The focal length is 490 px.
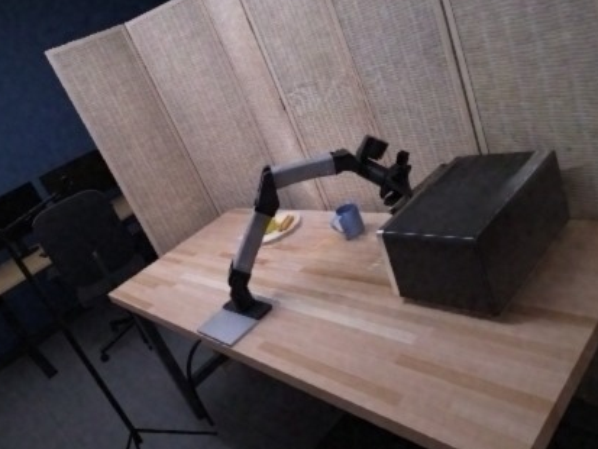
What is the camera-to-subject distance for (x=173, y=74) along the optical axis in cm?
229.1

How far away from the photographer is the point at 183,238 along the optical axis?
245.8 cm

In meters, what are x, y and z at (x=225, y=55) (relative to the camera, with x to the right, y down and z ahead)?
(-0.339, -0.774, 2.224)

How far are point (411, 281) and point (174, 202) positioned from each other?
1507 mm

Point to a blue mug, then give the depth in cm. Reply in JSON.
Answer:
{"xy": [346, 219], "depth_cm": 170.9}

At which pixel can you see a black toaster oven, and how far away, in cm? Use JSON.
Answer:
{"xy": [465, 236], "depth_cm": 104.7}

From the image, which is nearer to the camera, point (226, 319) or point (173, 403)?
point (226, 319)

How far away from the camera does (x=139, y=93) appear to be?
2275 mm

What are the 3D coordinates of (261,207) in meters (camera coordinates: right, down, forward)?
(-0.109, -0.049, 1.414)

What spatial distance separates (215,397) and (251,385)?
7.98 inches

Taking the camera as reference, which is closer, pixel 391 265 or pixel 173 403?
pixel 391 265

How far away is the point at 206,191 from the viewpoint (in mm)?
2535

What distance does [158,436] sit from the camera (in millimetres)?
2451

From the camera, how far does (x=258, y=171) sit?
2461 mm

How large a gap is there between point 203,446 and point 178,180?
4.093 feet

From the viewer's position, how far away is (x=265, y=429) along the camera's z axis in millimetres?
2220

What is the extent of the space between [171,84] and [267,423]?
5.335 ft

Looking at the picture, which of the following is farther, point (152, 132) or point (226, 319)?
point (152, 132)

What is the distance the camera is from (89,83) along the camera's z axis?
2.118m
